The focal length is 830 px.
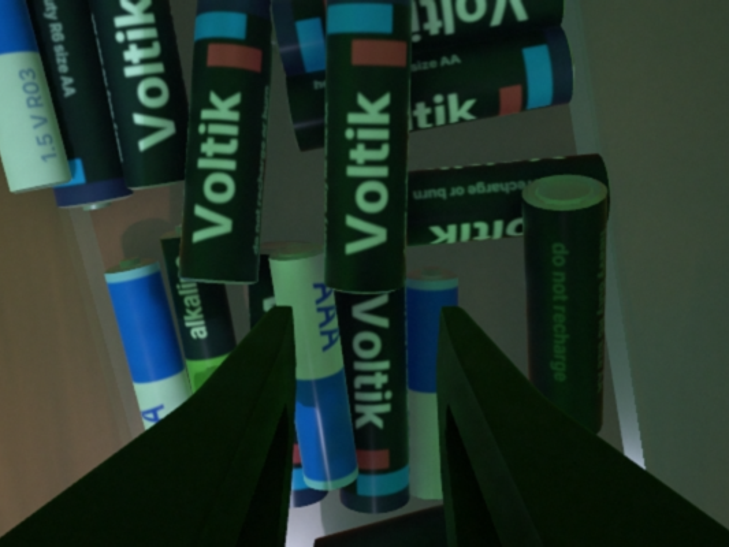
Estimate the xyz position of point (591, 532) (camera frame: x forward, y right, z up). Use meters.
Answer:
(0.064, 0.017, -0.020)

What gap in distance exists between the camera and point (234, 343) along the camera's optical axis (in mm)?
160

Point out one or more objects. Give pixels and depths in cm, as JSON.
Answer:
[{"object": "battery", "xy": [369, 85], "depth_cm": 13.0}]

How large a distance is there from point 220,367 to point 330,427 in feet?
0.18

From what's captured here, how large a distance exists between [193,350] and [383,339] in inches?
1.42

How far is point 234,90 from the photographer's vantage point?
0.463 ft

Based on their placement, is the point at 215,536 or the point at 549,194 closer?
the point at 215,536

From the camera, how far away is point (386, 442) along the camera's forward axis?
0.16m

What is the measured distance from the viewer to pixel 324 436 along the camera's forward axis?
0.15m

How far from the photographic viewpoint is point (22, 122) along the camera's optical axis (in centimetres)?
13.7

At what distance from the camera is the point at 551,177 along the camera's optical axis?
0.14 m

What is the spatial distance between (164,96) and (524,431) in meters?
0.09

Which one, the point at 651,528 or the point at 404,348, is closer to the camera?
the point at 651,528

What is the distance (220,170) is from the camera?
0.14 metres

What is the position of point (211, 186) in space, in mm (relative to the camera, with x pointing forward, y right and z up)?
(141, -26, 15)

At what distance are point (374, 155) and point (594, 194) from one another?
37 mm

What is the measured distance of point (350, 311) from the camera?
152 millimetres

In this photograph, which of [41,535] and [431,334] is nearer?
[41,535]
